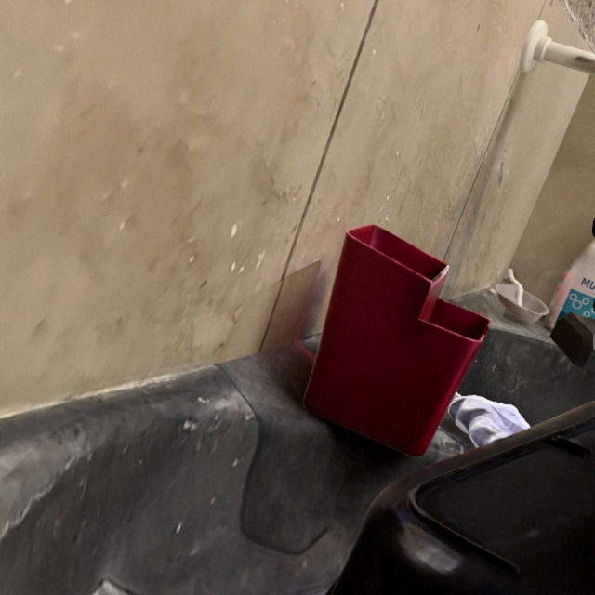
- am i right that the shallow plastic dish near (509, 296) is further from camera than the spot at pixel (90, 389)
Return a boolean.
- true
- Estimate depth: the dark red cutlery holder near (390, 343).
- 0.464 meters
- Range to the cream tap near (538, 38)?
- 0.736 meters
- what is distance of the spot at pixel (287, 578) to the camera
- 0.479 meters
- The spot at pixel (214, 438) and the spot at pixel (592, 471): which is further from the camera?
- the spot at pixel (214, 438)
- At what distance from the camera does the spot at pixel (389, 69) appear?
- 0.505 meters
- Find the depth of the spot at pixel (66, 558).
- 0.353 meters
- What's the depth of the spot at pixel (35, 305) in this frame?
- 0.316 meters
